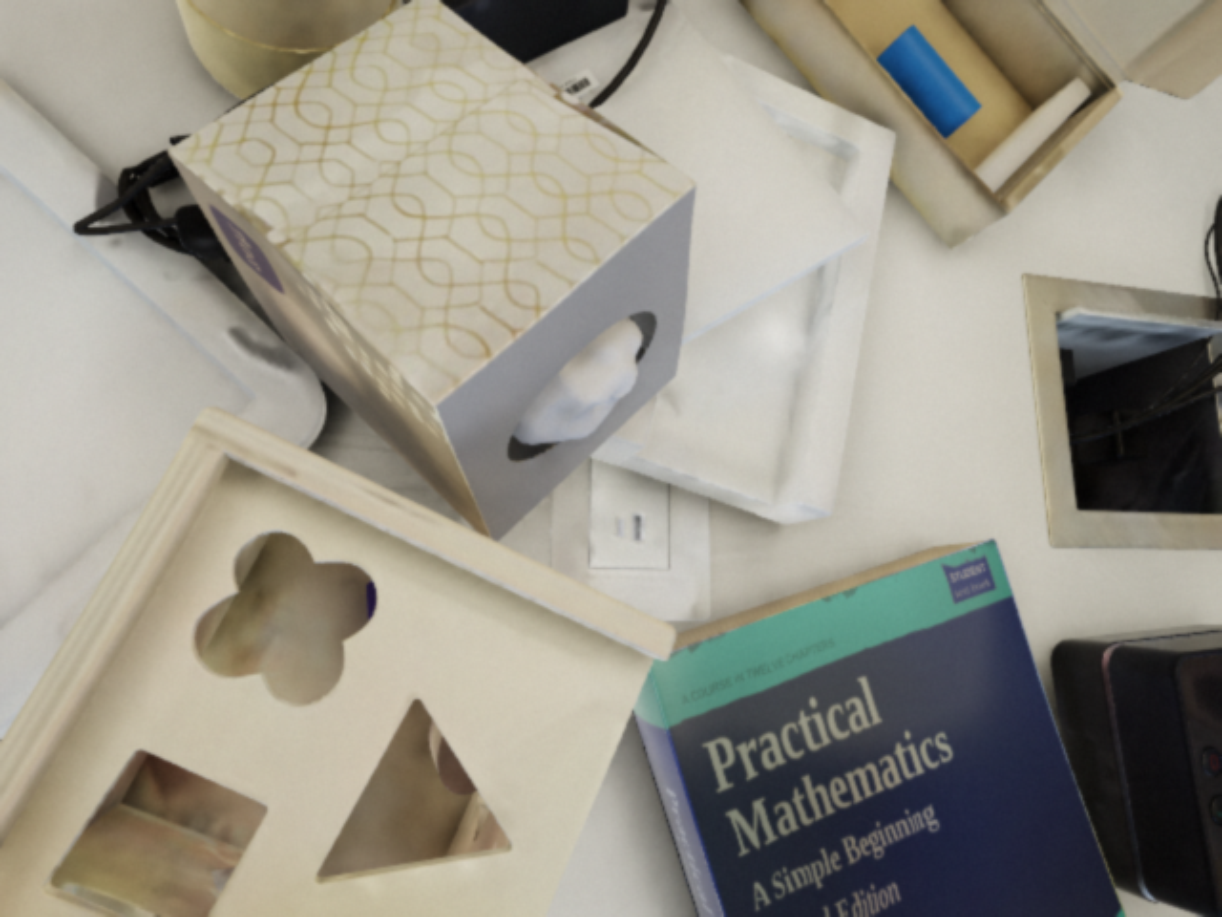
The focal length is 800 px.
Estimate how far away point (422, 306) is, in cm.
22.1
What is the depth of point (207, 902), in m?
0.247
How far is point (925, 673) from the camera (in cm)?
35.6
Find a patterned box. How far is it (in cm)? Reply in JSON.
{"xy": [375, 190], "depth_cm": 23.9}
